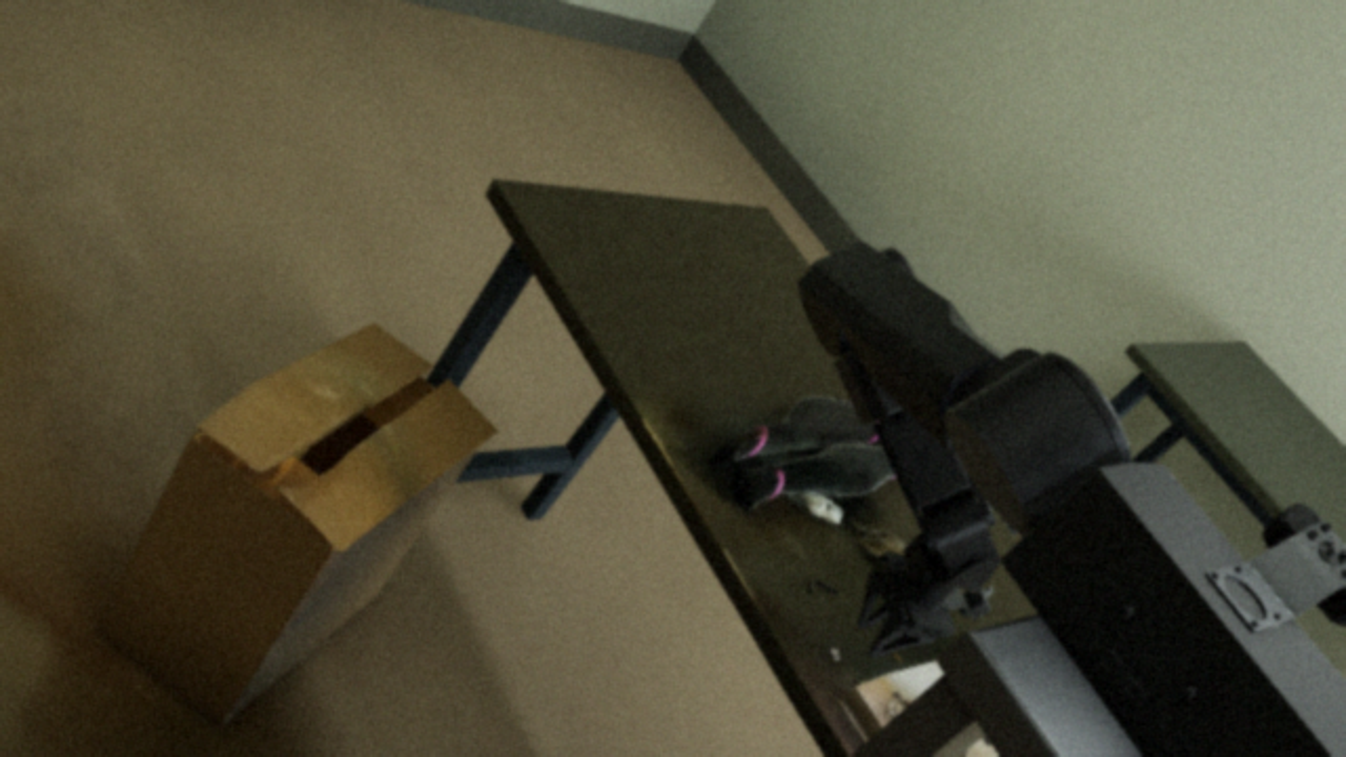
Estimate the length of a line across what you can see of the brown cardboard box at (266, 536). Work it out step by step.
Real size ~ 62.0 cm
Edges: (157, 677), (412, 350)
Size in pixels = sqrt((412 - 157)**2 + (677 - 350)**2) = 415 px
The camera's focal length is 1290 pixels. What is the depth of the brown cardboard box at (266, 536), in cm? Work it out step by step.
Distance from the camera = focal length * real size / size in pixels = 1290 * 62.0 / 415 = 192.7 cm
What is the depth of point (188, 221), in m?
2.721
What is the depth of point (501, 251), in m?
3.290
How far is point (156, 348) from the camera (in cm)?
242.6
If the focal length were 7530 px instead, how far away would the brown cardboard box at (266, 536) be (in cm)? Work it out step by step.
Distance from the camera = focal length * real size / size in pixels = 7530 * 62.0 / 415 = 1125.0 cm
